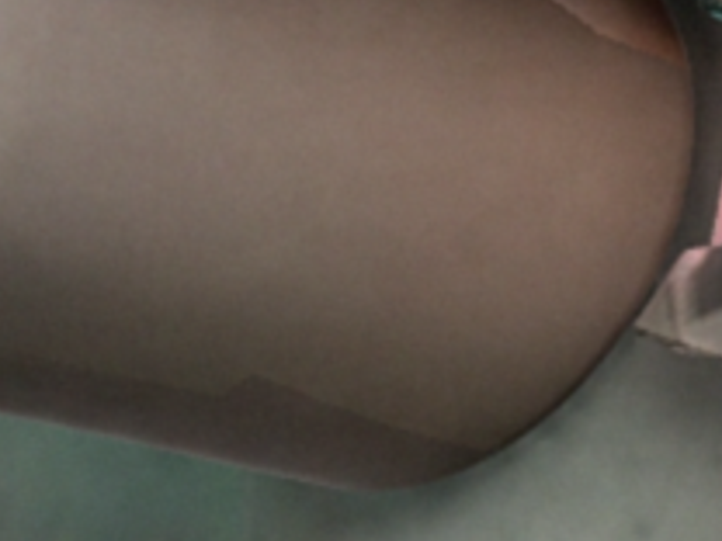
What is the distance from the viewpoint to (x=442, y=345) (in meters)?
1.111

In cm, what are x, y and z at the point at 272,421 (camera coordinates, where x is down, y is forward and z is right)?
(2.3, 111.6, -1.3)

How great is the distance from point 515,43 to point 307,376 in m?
0.059

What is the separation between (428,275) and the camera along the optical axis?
1.102 metres

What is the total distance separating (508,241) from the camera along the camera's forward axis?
3.632 feet

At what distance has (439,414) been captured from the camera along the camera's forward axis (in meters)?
1.124

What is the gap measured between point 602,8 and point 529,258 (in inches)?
1.65

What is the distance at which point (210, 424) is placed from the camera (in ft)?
3.658

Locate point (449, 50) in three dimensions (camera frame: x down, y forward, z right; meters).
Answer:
(-0.033, 1.100, 0.013)

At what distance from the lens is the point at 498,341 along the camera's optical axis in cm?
111.6

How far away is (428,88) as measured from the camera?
1.096 m

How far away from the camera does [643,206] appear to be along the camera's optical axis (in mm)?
1120

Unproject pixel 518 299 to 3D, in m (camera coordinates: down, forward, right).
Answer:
(0.004, 1.113, 0.024)

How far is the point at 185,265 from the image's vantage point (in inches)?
42.51
